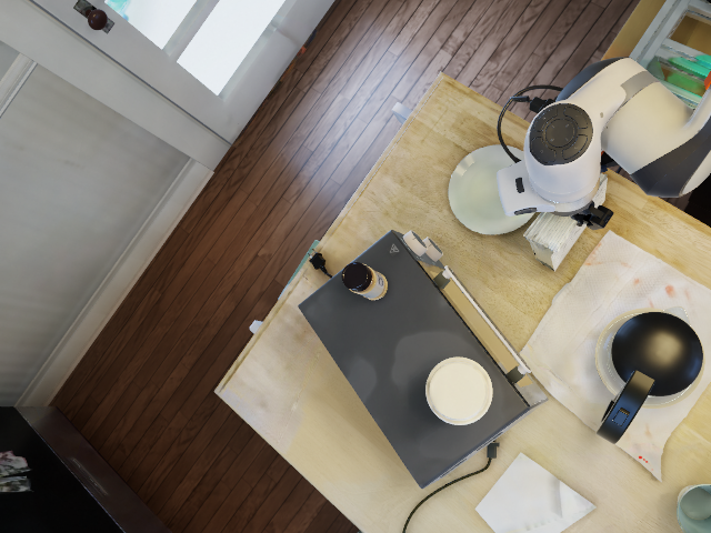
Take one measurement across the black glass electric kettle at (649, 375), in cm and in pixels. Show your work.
True size: about 14.3 cm
Edge pixels: (599, 375), (701, 375)
Apparent size = 701 - 599 = 102 px
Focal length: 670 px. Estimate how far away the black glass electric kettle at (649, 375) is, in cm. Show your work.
Depth = focal length * true size / apparent size = 670 * 14.3 / 102 = 93.9 cm
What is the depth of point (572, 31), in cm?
215.5
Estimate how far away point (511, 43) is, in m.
2.214
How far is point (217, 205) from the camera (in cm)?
246.2
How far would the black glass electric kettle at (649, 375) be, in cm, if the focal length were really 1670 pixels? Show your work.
Depth = focal length * true size / apparent size = 1670 * 14.3 / 102 = 234.1 cm
